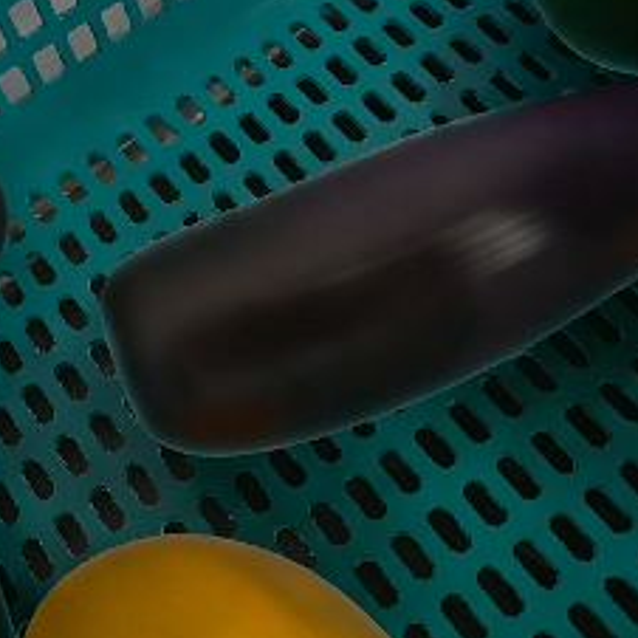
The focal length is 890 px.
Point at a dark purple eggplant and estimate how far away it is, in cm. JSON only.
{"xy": [207, 357], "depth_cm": 15.7}
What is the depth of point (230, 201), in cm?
23.3
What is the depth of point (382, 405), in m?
0.170
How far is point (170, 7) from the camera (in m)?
0.234
